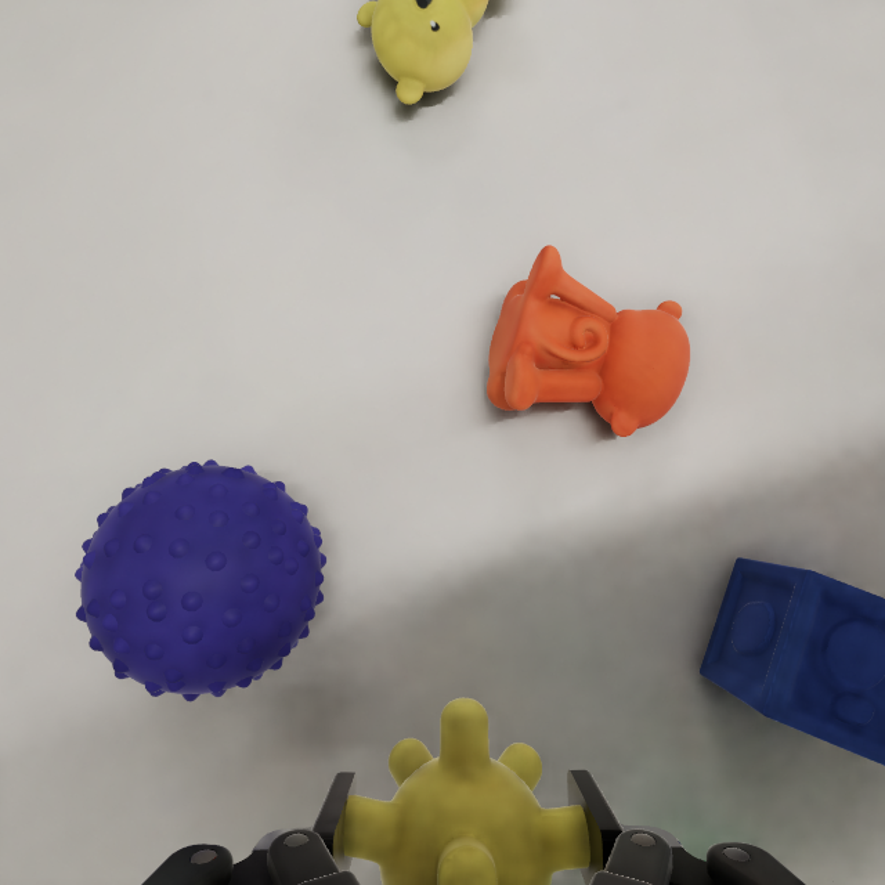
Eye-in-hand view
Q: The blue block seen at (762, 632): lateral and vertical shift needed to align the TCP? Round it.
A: Right by 12 centimeters, up by 4 centimeters
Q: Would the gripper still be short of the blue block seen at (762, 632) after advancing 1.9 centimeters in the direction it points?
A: Yes
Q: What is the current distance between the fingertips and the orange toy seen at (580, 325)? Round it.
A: 17 centimeters
